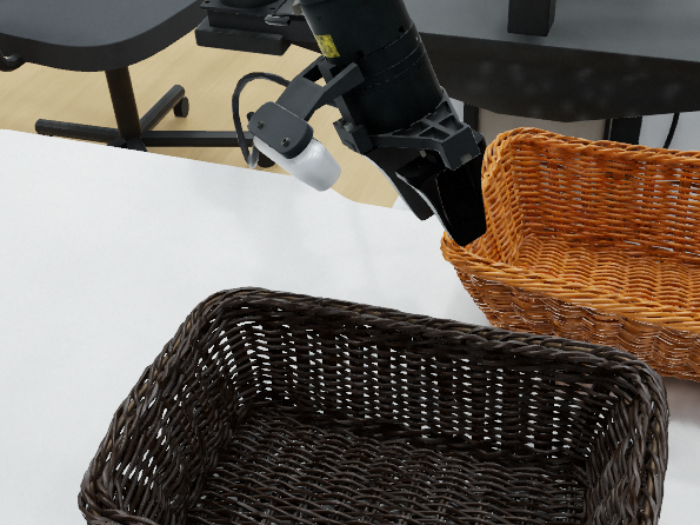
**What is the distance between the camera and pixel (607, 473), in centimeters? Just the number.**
52.7

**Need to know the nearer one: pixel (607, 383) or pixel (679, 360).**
pixel (607, 383)

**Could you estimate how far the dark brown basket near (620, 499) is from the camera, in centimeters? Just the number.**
48.6

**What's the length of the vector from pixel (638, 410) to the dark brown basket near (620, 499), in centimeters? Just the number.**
5.8

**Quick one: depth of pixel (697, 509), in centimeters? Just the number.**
58.4

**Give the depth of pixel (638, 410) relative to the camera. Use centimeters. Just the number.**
52.2

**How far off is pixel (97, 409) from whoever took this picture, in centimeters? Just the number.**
67.7

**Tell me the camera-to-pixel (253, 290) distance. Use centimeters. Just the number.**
61.9

